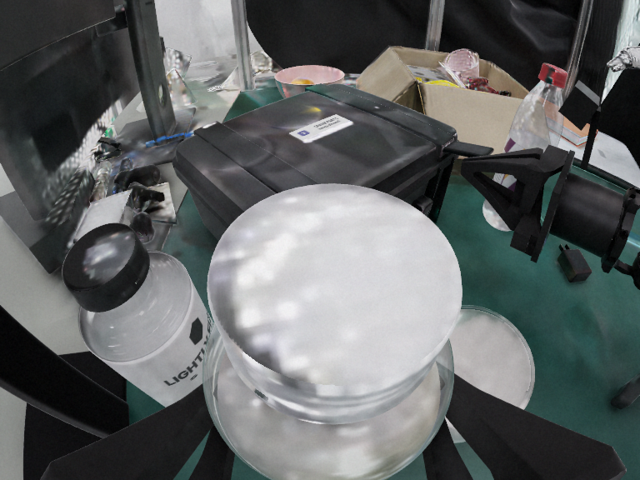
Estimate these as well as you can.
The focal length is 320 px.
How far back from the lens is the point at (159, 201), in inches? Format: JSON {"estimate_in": 15.3}
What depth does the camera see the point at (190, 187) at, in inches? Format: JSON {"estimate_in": 11.7}
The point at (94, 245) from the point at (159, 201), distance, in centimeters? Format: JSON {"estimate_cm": 29.9}
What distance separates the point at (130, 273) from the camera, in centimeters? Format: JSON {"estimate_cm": 11.3}
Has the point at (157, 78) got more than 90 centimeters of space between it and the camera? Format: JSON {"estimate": false}
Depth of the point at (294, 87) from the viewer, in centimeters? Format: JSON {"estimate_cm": 57.9}
